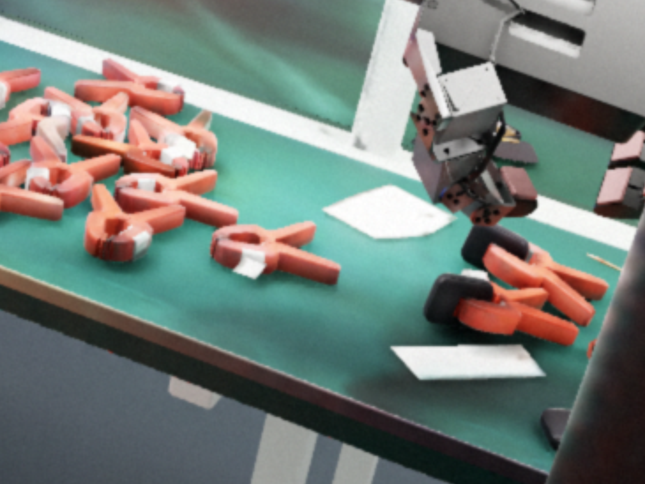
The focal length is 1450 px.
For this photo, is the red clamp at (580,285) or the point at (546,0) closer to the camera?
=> It's the point at (546,0).
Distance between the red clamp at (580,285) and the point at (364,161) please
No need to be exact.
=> It's about 21 cm.
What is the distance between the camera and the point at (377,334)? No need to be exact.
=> About 89 cm from the camera.
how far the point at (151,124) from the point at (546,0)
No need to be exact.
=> Just about 37 cm.
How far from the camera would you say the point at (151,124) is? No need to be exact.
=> It's 106 cm away.
